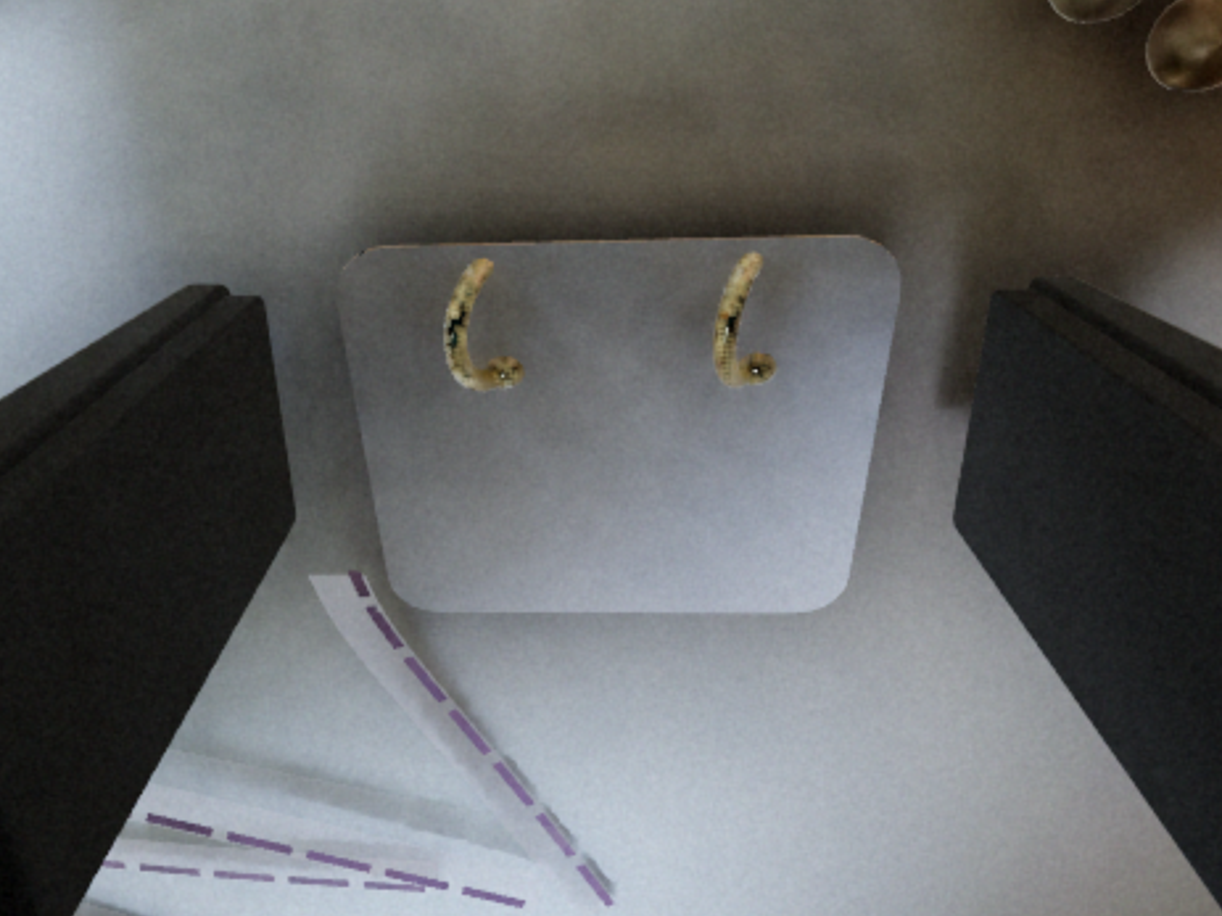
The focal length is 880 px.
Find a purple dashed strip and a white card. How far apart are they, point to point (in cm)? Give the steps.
Purple dashed strip: pixel (452, 732), depth ≈ 10.7 cm
White card: pixel (750, 378), depth ≈ 8.1 cm
Difference in the image plane ≈ 5.3 cm
Depth difference = 10.7 - 8.1 = 2.6 cm
Distance = sqrt(difference in the image plane^2 + depth difference^2) = sqrt(5.3^2 + 2.6^2) = 5.9 cm
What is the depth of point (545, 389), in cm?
8.3
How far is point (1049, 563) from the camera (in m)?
0.062
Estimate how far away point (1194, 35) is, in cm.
6.9
